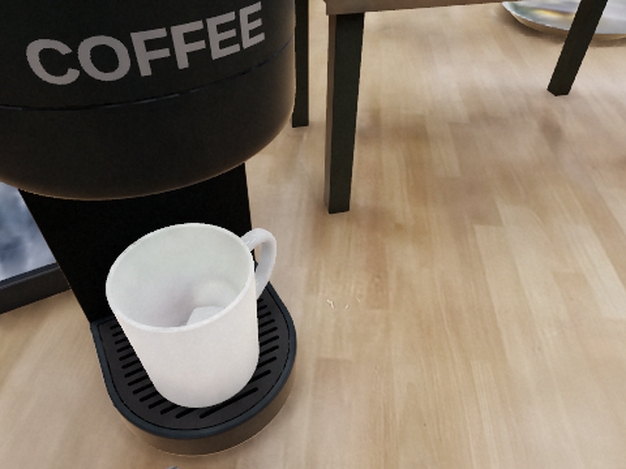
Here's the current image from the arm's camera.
- Is it the spot at pixel (234, 344) or the white cup at (168, 285) that's closer to the camera?
- The spot at pixel (234, 344)
- What's the 3D distance the white cup at (168, 285) to the spot at pixel (411, 244)? Use mm. Say it as you would aloud.
- Two hundred sixteen millimetres
- Tell me whether the spot at pixel (317, 467) is closer to the camera than the spot at pixel (407, 323).
- Yes
- Which is nearest the camera out of the spot at pixel (121, 276) and the spot at pixel (292, 48)?
- The spot at pixel (292, 48)
- If I'm looking through this camera, how far away is the spot at pixel (411, 244)? Use mm. Say it as you would aloud.
- Four hundred two millimetres
- need distance the spot at pixel (292, 48) to the spot at pixel (407, 323)
Use mm. Say it as you would aloud.
- Two hundred thirty-nine millimetres
- Depth estimate for the spot at pixel (617, 295), please. Use mm. Say it as you would aloud.
- Three hundred sixty-three millimetres
